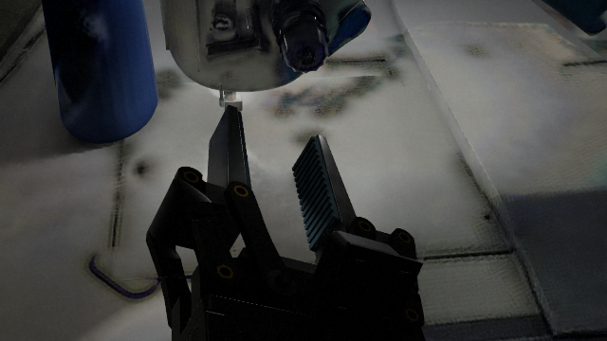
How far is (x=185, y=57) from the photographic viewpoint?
35.0cm

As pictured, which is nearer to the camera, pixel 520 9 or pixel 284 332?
pixel 284 332

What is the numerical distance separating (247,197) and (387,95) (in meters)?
0.26

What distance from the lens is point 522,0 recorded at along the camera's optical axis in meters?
0.58

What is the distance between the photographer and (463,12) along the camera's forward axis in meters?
0.57

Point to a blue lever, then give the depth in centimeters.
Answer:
(350, 27), 33.7 centimeters

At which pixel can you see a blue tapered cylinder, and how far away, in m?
[94, 54], 0.392 m

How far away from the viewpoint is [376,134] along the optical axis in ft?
1.50

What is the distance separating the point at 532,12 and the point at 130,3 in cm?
34.6

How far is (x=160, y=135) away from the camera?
1.464 ft

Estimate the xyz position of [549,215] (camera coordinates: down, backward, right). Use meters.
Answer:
(0.026, -0.388, 0.142)

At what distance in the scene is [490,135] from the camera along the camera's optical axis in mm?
441

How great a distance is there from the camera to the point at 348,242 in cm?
20.2

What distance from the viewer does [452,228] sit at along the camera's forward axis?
0.40 meters

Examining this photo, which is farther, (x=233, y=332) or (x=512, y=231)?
(x=512, y=231)

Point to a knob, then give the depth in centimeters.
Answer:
[311,41], 29.6 centimeters

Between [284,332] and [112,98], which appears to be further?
[112,98]

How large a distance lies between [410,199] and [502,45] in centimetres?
18.6

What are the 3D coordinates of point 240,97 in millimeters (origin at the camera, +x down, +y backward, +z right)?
(-45, -406, -38)

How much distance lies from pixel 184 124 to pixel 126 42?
7.5 centimetres
